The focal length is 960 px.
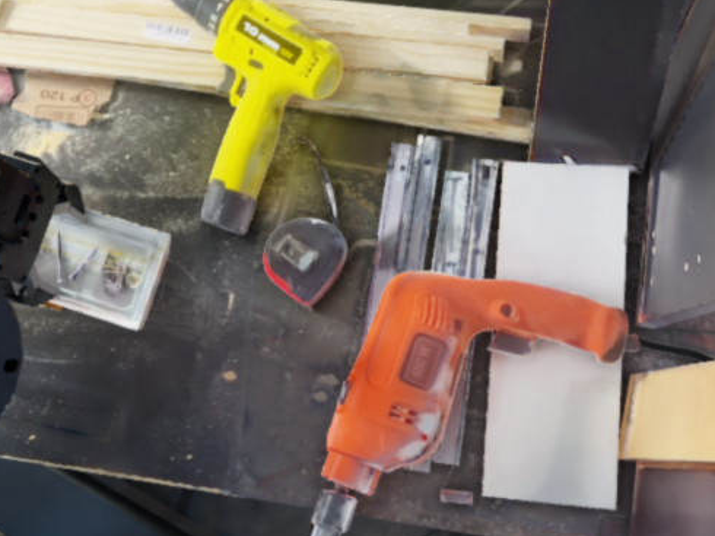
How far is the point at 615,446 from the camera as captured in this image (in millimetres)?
749

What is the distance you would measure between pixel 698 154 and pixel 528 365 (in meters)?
0.204

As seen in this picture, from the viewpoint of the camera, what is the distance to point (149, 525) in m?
1.379

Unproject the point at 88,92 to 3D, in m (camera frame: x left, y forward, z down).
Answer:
(0.248, 0.878, -0.161)

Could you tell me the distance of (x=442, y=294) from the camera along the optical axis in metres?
0.739

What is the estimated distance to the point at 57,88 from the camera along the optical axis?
0.883 meters

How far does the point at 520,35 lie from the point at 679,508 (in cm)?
40.7

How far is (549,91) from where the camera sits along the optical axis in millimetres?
760

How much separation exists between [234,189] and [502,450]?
0.995ft

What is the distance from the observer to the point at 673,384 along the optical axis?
2.282 ft

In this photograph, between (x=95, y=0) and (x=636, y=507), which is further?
(x=95, y=0)

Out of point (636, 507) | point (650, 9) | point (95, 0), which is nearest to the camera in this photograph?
point (650, 9)

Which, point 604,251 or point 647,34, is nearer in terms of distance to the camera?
point 647,34

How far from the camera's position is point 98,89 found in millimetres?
877

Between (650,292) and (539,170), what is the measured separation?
134 millimetres

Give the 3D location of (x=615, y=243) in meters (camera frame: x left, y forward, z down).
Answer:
(-0.207, 0.783, -0.020)

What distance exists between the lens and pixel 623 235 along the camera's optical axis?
30.86 inches
